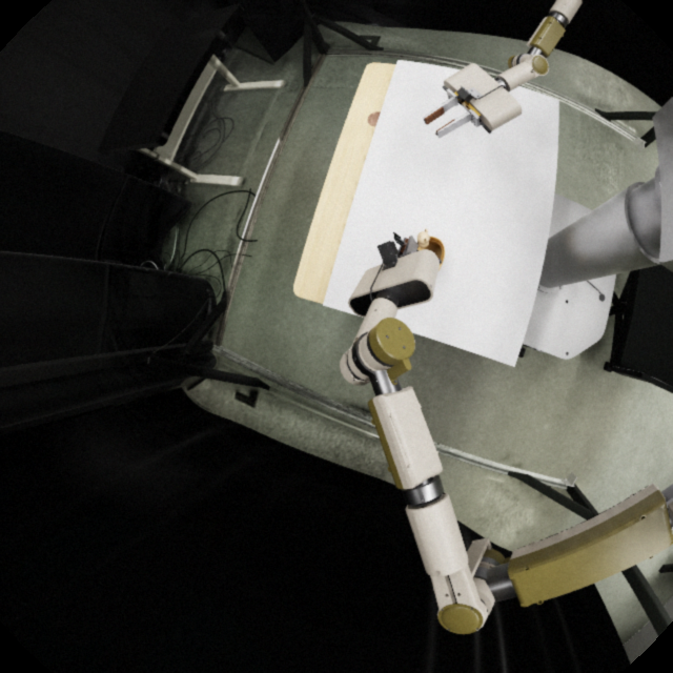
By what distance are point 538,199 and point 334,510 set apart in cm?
131.5

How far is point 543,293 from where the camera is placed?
866mm

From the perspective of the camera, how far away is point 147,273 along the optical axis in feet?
3.90

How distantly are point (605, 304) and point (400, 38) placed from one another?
75.10 inches

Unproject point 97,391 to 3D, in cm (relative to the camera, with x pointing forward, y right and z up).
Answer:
(90.3, -92.1, -21.3)

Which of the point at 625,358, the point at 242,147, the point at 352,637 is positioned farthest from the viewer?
the point at 242,147

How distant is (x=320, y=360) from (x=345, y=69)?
174.4 centimetres

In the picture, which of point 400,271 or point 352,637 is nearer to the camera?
point 400,271

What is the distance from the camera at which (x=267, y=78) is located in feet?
4.84

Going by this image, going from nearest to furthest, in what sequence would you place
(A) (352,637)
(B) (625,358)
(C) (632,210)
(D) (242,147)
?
1. (C) (632,210)
2. (A) (352,637)
3. (B) (625,358)
4. (D) (242,147)

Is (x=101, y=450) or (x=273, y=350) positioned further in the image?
(x=273, y=350)

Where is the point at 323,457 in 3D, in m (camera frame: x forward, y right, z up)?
(1.525, -0.070, -0.645)

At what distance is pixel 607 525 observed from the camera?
0.20 meters

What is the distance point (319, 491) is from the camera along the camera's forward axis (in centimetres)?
123.6

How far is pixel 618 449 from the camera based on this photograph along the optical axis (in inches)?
42.27

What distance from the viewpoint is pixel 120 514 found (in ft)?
2.33

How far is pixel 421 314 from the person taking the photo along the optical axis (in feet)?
2.26

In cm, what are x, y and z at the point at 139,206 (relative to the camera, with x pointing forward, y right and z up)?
(136.0, -111.8, 73.6)

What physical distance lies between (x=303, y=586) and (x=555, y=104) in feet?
5.32

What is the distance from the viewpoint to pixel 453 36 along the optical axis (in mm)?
1133

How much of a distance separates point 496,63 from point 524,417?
201.3cm

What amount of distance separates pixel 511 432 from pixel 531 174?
3.827 ft

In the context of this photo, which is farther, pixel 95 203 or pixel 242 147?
pixel 242 147
